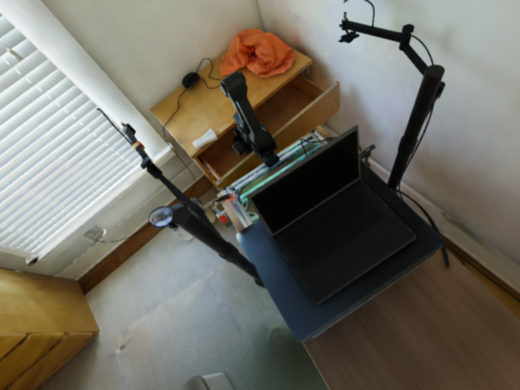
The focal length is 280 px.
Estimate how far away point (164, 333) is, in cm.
179.6
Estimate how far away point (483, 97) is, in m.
0.95
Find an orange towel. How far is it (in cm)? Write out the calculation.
Position in the image: (265, 57)
Opposite edges: (226, 52), (295, 55)
Size in the image = sqrt((295 - 226)^2 + (55 - 52)^2) = 69 px
Real size ≈ 38.3 cm
Distance from the camera = focal length * real size / size in the image = 280 * 38.3 / 69 = 155.4 cm
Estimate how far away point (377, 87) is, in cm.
132.0
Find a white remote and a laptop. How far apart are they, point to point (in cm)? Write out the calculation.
White remote: pixel (196, 143), depth ≈ 138.0 cm
Laptop: pixel (338, 236), depth ≈ 86.3 cm
Gap across the image ≈ 66.8 cm
Depth gap = 138.0 - 86.3 = 51.7 cm
Total distance = sqrt(gap across the image^2 + depth gap^2) = sqrt(66.8^2 + 51.7^2) = 84.5 cm
